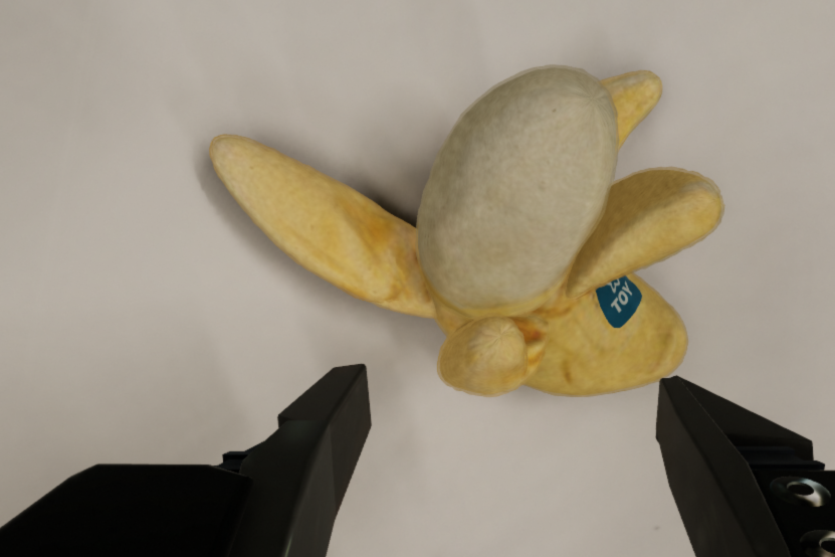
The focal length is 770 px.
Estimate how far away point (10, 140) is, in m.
0.168
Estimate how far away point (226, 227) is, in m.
0.192
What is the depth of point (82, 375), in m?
0.189
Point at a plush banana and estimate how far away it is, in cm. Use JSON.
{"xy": [527, 168], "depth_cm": 14.8}
